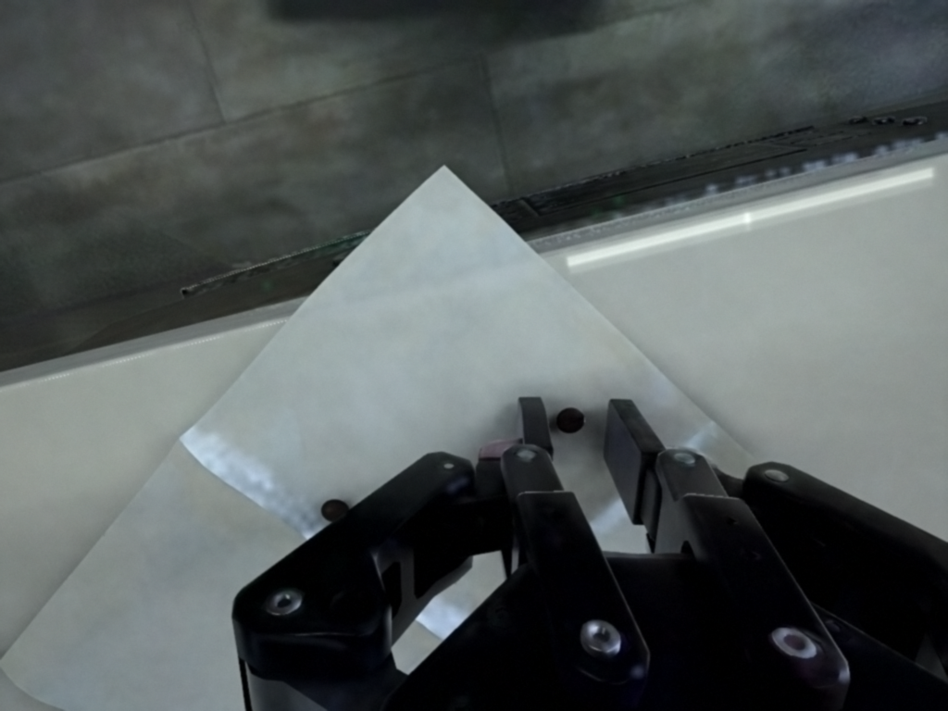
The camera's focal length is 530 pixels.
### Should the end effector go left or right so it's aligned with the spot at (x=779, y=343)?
Right.

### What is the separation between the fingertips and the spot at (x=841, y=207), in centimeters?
10.6 cm.

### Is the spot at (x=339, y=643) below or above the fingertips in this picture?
Below.

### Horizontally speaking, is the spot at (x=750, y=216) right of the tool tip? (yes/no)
Yes.

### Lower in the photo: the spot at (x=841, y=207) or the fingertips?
The fingertips.

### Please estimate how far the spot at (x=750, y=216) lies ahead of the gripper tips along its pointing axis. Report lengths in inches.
0.5 in.

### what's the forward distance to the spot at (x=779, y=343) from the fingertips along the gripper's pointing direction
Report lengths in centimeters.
1.3 cm.

